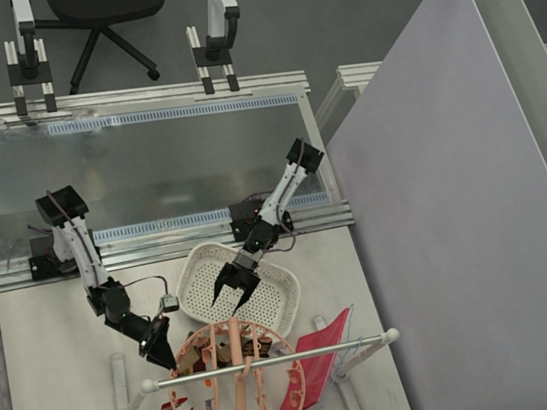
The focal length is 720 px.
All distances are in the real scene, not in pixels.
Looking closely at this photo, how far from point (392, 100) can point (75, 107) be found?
101.3 centimetres

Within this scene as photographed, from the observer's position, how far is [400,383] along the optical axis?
7.238ft

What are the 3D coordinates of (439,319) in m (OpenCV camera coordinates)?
(0.461, 0.318, 1.993)

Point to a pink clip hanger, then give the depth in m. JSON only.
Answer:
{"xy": [236, 348], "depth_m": 1.738}

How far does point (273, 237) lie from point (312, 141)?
0.599 m

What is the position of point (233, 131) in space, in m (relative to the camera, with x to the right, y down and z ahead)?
(-0.134, -0.248, 2.413)

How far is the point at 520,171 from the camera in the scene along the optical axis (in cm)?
157.6

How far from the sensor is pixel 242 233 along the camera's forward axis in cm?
226.2

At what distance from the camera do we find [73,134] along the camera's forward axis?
2265 millimetres

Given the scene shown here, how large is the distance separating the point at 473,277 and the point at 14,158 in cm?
138.2

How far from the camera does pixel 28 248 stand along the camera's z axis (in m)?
2.085

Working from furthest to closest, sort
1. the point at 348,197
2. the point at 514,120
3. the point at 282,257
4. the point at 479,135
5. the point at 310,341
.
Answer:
the point at 348,197, the point at 282,257, the point at 310,341, the point at 479,135, the point at 514,120

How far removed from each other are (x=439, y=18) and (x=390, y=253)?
29.57 inches

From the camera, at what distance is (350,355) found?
7.228 feet

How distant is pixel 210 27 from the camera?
7.887ft

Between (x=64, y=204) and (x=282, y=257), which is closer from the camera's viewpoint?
(x=64, y=204)

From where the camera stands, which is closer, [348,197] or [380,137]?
[380,137]

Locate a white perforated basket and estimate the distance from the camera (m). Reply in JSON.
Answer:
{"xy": [194, 266], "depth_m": 2.186}

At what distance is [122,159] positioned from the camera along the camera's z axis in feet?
7.451
